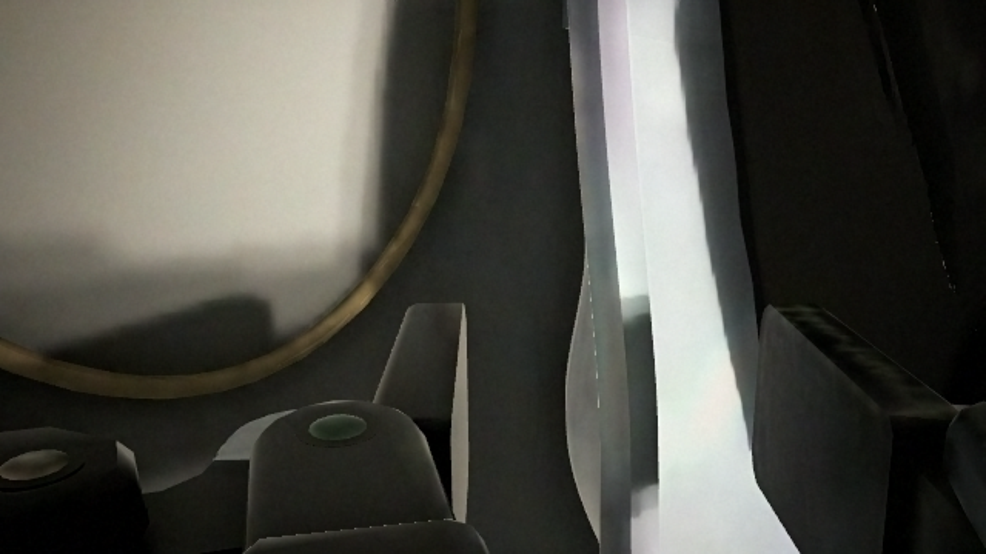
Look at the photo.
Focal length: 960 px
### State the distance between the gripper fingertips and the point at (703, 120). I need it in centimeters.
6.7 centimetres

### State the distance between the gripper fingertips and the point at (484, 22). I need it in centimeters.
6.0 centimetres

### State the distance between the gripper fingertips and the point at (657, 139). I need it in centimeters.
5.9 centimetres

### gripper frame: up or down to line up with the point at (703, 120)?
up

